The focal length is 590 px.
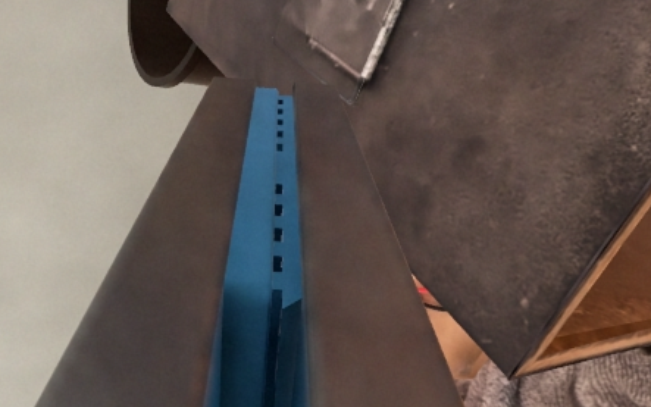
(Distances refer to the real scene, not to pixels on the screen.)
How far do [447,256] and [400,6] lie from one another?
73 millimetres

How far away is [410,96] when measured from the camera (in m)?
0.168

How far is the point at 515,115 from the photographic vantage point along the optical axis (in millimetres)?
142

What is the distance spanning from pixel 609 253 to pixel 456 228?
0.121ft

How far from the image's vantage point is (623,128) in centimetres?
12.2

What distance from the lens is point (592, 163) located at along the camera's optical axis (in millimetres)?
127

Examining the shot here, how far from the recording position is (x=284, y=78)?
217 millimetres

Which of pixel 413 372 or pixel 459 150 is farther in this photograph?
pixel 459 150

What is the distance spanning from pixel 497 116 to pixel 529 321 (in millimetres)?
48

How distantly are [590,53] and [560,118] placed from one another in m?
0.015

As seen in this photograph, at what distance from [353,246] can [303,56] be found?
0.172 meters

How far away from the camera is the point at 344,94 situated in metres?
0.186

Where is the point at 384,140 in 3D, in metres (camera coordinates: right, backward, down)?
(0.017, -0.176, -0.019)

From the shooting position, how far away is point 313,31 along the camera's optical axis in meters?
0.199

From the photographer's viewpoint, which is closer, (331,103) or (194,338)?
(194,338)

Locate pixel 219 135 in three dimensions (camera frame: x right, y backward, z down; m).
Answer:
(-0.010, -0.057, -0.007)

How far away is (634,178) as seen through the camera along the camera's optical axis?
0.121 meters

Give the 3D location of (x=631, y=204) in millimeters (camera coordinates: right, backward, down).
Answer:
(60, -121, 0)

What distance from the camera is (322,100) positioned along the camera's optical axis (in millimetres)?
71

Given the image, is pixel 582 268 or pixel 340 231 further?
pixel 582 268

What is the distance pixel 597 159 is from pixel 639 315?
8.0 centimetres

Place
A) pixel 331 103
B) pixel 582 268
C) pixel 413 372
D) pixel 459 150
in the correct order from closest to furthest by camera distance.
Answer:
1. pixel 413 372
2. pixel 331 103
3. pixel 582 268
4. pixel 459 150

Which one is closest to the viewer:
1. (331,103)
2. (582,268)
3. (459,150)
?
(331,103)
